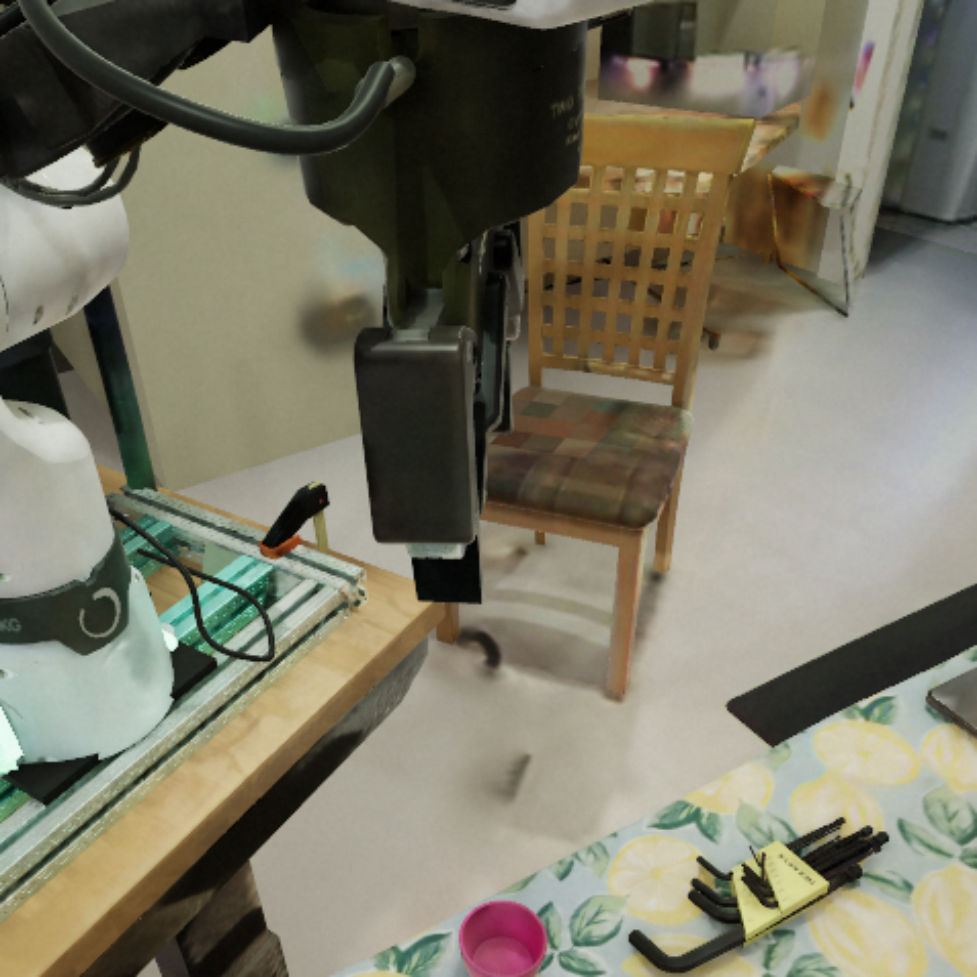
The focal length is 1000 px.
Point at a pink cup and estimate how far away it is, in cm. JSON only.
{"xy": [494, 955], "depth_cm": 68.5}
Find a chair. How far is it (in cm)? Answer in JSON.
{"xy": [586, 453], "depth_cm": 183.2}
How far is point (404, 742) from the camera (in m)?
1.901
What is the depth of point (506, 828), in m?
1.719
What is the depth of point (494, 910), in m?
0.687
